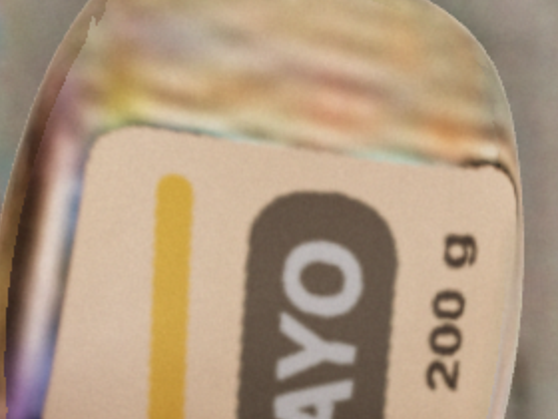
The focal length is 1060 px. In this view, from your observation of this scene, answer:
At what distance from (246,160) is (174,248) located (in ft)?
0.051

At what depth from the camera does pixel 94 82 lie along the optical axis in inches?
5.85

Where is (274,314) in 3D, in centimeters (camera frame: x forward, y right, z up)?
(14.7, -0.1, -1.5)

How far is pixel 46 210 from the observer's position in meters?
0.150

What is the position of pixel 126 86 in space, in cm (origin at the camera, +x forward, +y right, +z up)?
(14.7, -2.1, 1.7)

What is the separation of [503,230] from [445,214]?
0.036 ft

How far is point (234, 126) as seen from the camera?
14.6cm

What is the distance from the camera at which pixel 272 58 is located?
0.478 feet

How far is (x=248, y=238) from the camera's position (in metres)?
0.147

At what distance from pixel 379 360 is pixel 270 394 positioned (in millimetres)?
16

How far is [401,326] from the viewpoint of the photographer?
0.148m

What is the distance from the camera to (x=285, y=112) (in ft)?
0.478

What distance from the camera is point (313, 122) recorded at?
14.6 centimetres

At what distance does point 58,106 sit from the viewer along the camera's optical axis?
0.497 feet

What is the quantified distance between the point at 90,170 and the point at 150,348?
0.086 ft

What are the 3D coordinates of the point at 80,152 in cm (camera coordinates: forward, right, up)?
(14.8, -2.8, 0.8)

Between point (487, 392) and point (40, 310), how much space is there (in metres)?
0.066

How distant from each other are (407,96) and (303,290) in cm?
3.0
